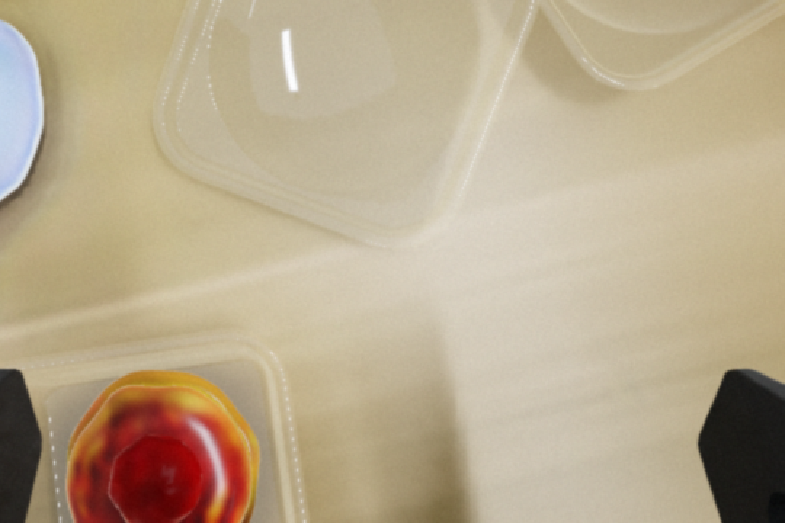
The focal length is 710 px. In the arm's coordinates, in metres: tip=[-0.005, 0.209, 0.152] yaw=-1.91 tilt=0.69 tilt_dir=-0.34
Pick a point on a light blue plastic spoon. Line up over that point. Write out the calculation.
Light blue plastic spoon: at (2, 138)
Going straight down, the gripper lands at: (347, 374)
Offset right in the image ~ -0.086 m
Offset up in the image ~ 0.059 m
Image right, in the arm's axes = (cos(yaw), sin(yaw)) = (cos(-1.91), sin(-1.91)) = (-0.333, -0.943)
Image up, in the arm's axes = (-sin(yaw), cos(yaw)) = (0.943, -0.333)
Move = offset right * image right + offset up * image up = -0.086 * (-0.333, -0.943) + 0.059 * (0.943, -0.333) = (0.084, 0.061) m
New position = tip + move = (-0.005, 0.209) + (0.084, 0.061) = (0.079, 0.270) m
Length of the move = sqrt(0.084**2 + 0.061**2) = 0.104 m
Lined up before the move (within 0.02 m)? 0.104 >= 0.02, so no
